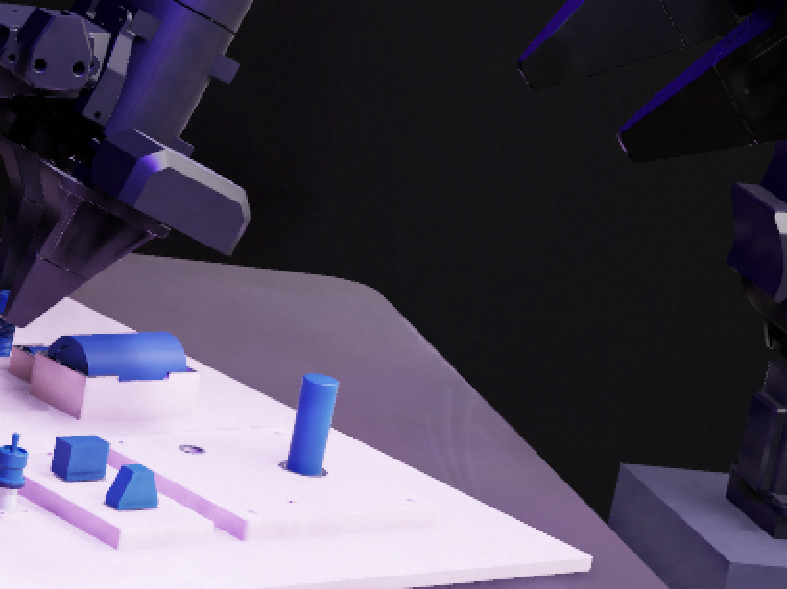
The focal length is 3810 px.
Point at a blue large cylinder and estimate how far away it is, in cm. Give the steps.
Position in the image: (119, 350)
Opposite edges: (50, 356), (185, 356)
Apparent size = 185 - 50 = 135 px
Real size ≈ 6.3 cm
Depth = focal length * real size / apparent size = 3810 * 6.3 / 135 = 177.8 cm
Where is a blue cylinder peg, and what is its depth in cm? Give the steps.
Position in the image: (315, 421)
Opposite edges: (303, 473), (321, 374)
Apparent size = sqrt((321 - 303)^2 + (473 - 374)^2) = 101 px
Real size ≈ 4.4 cm
Depth = focal length * real size / apparent size = 3810 * 4.4 / 101 = 166.0 cm
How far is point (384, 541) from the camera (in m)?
1.610
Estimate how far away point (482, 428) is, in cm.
184.0
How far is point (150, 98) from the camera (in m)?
1.624
